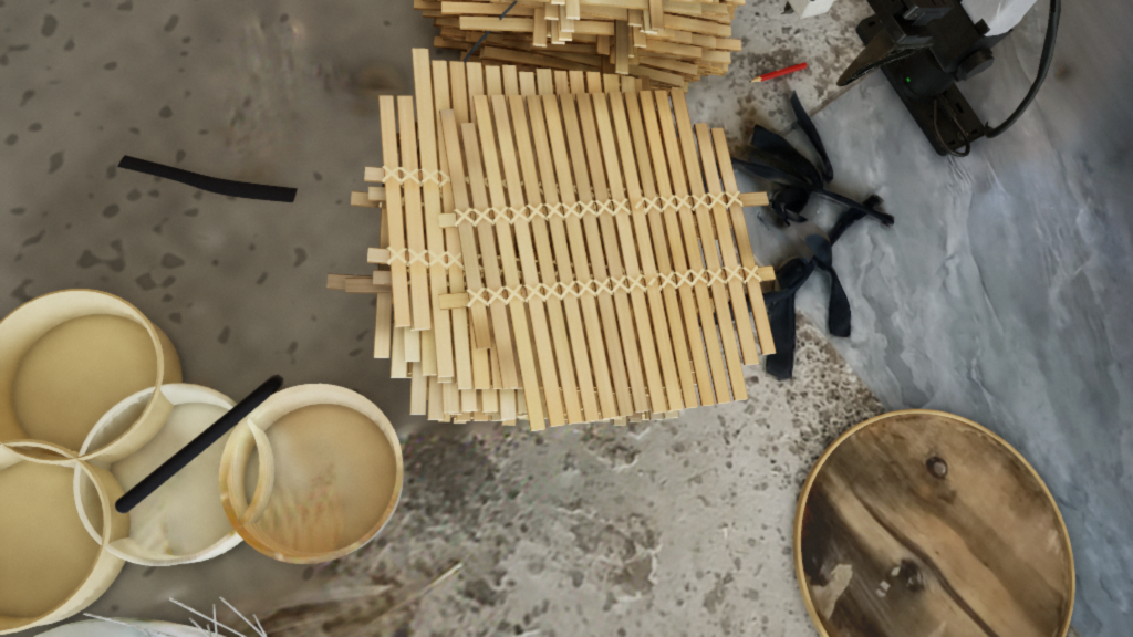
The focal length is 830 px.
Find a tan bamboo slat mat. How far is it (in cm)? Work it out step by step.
Pixel: (714, 278)
Edge pixels: (463, 264), (753, 256)
Apparent size = √((753 - 463)² + (264 - 256)²) = 290 px
Actual size ≈ 28.3 cm
Depth = focal length · actual size / apparent size = 830 · 28.3 / 290 = 81.0 cm
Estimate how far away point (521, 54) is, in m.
0.917
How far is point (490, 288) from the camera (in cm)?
74.9
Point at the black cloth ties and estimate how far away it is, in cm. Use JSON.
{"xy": [797, 272], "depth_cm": 94.0}
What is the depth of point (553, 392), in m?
0.732
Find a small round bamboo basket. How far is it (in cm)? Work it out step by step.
Pixel: (341, 497)
Edge pixels: (219, 473), (403, 473)
Apparent size = 403 - 219 = 184 px
Actual size ≈ 16.5 cm
Depth = focal length · actual size / apparent size = 830 · 16.5 / 184 = 74.4 cm
